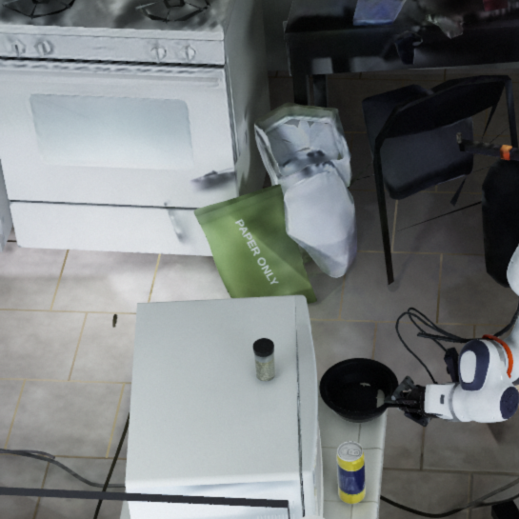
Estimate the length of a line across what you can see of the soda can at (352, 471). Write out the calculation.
Physical size ≈ 5.9 cm
Endpoints: (337, 472), (364, 471)
Size in pixels = √((364 - 337)² + (472 - 471)²) = 27 px
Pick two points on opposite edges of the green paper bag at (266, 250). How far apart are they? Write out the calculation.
Physical size ≈ 25.3 cm
Endpoints: (217, 267), (295, 242)
Size in pixels = √((295 - 217)² + (267 - 242)²) = 82 px
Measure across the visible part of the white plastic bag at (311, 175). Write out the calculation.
Physical size ≈ 57.0 cm
Endpoints: (290, 102), (341, 276)
Size in pixels = √((341 - 290)² + (276 - 102)²) = 181 px
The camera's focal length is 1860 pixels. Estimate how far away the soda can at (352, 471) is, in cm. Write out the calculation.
Distance from the camera = focal length × physical size / size in pixels = 1860 × 5.9 / 27 = 406.4 cm
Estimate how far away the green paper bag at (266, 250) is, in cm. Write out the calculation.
Distance from the camera = focal length × physical size / size in pixels = 1860 × 25.3 / 82 = 573.9 cm
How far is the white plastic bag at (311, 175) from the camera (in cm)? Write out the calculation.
Distance from the camera = focal length × physical size / size in pixels = 1860 × 57.0 / 181 = 585.7 cm
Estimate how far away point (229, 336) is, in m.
4.044
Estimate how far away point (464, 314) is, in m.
5.838
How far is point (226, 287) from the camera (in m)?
5.752
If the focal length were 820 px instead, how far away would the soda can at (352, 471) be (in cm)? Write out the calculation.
Distance from the camera = focal length × physical size / size in pixels = 820 × 5.9 / 27 = 179.2 cm
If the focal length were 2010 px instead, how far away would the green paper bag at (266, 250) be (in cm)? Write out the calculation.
Distance from the camera = focal length × physical size / size in pixels = 2010 × 25.3 / 82 = 620.2 cm
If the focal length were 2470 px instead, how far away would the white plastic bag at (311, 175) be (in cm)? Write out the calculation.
Distance from the camera = focal length × physical size / size in pixels = 2470 × 57.0 / 181 = 777.8 cm
